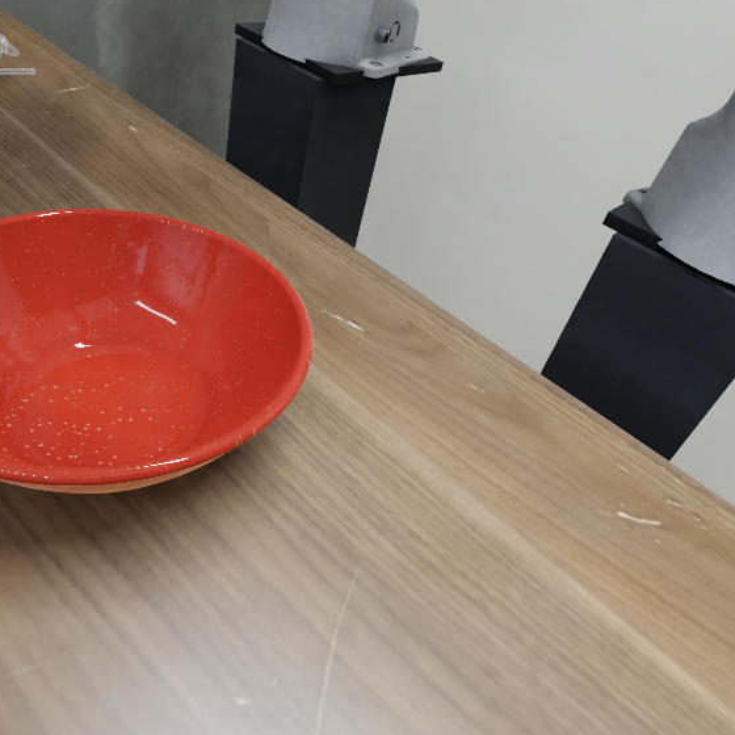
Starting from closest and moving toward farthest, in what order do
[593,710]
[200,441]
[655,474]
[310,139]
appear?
[593,710]
[200,441]
[655,474]
[310,139]

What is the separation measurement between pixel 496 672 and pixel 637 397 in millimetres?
420

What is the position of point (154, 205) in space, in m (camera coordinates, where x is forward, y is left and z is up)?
(0.418, 0.141, 0.107)

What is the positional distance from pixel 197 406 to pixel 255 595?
93mm

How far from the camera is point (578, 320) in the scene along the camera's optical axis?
601 millimetres

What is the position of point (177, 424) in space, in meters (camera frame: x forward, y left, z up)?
(0.279, 0.083, -0.025)

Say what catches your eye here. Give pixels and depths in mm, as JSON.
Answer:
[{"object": "red bowl", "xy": [58, 355], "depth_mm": 293}]

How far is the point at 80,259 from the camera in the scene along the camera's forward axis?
0.30 metres

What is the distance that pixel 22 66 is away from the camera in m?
0.55

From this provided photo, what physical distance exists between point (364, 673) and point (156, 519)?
9.5 centimetres

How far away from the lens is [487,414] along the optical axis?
0.34m

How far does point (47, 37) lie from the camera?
997 millimetres

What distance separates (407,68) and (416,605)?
69.6 cm

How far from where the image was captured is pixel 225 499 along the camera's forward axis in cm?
26.0

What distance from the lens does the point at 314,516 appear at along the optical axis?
0.864 ft

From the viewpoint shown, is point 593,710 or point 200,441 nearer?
point 593,710

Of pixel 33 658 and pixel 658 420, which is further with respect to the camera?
pixel 658 420

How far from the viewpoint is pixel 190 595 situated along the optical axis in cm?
22.7
